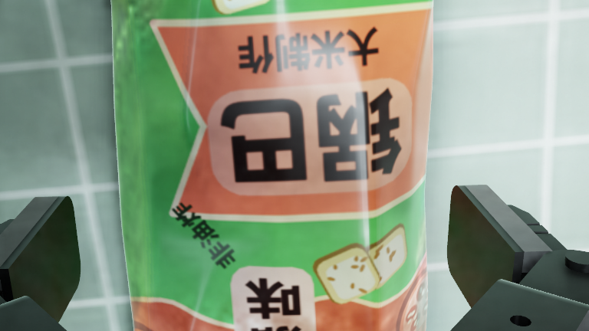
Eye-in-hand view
Operator: whats the distance gripper tips -> the spot at (296,181)
Robot: around 0.012 meters
Operator: Please report the distance between the lens and the spot at (2,155).
Robot: around 0.191 meters
Operator: Suppose you drive the end effector forward by 0.09 meters. Would you still come up short of the spot at (43,190)?
Robot: no
